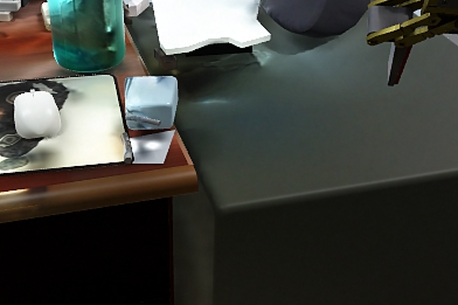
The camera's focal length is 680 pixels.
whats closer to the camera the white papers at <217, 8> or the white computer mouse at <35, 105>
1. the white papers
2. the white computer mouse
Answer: 2.
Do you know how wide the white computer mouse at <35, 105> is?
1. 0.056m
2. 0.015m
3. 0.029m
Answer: 1.
